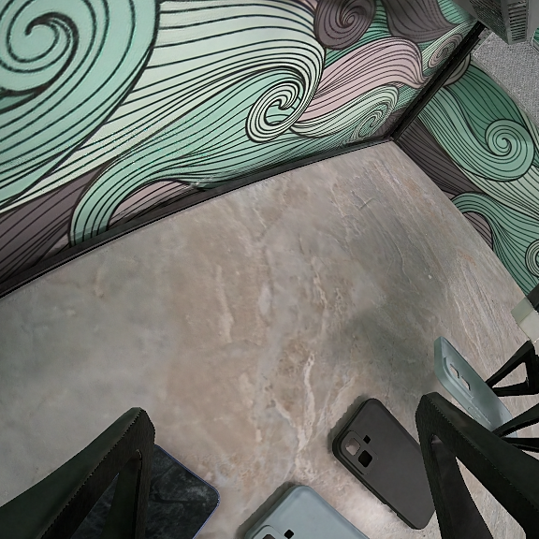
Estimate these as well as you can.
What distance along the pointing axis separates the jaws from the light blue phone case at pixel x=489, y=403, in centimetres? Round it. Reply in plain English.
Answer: The forward distance from the fingertips along the tool axis to the light blue phone case at pixel x=489, y=403 is 9 cm.
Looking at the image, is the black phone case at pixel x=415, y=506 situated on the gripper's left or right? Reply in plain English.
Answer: Measured against the claw, the black phone case at pixel x=415, y=506 lies right.
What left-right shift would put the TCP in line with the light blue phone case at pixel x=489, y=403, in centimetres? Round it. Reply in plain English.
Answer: The lateral shift required before the jaws line up with the light blue phone case at pixel x=489, y=403 is 20 cm to the right.
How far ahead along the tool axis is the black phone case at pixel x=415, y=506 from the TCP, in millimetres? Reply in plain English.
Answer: The approach depth from the fingertips to the black phone case at pixel x=415, y=506 is about 38 mm.
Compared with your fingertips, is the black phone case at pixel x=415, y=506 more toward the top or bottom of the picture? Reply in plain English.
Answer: The black phone case at pixel x=415, y=506 is closer to the bottom edge than the fingertips.
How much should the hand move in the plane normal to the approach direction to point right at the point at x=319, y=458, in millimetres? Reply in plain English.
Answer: The sideways and vertical offset from the gripper's axis to the point at x=319, y=458 is 33 mm to the right and 172 mm down.
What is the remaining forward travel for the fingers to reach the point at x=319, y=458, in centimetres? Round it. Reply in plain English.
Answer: Depth-wise, along the approach, the point at x=319, y=458 lies in front of the fingers by 8 cm.
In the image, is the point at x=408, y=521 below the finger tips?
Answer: Yes.
